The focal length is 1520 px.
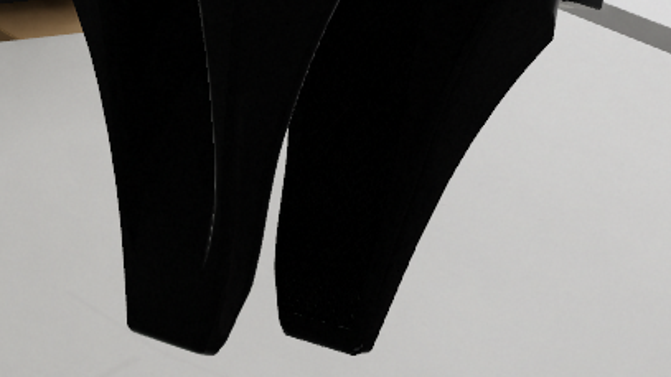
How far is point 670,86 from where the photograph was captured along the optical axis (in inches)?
24.93

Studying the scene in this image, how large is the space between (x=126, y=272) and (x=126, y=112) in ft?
0.090

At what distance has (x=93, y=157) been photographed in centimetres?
48.6

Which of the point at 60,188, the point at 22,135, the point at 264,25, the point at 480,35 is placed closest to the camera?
the point at 264,25

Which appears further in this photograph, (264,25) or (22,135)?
(22,135)

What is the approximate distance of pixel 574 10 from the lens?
79.9cm

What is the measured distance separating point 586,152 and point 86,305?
22.3cm

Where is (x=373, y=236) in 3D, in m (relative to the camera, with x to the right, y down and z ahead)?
(0.007, 0.008, 0.269)

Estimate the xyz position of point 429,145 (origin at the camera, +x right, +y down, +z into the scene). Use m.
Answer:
(0.016, -0.008, 0.266)

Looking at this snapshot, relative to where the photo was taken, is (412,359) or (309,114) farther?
(412,359)

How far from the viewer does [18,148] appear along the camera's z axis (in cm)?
48.4

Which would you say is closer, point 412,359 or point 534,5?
point 534,5

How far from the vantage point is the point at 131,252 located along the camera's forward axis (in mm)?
258

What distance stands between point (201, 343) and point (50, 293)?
162 mm

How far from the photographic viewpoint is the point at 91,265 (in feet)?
1.363

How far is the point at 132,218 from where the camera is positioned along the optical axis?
0.844 feet

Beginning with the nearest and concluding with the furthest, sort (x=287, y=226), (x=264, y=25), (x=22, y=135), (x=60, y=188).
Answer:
(x=264, y=25) → (x=287, y=226) → (x=60, y=188) → (x=22, y=135)

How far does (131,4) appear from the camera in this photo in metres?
0.253

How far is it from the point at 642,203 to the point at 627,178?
21 millimetres

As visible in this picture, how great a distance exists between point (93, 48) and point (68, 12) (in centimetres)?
40.5

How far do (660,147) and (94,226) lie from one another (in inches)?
9.00

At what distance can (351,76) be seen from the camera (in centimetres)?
27.8

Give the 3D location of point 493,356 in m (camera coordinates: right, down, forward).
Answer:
(0.041, 0.044, 0.398)
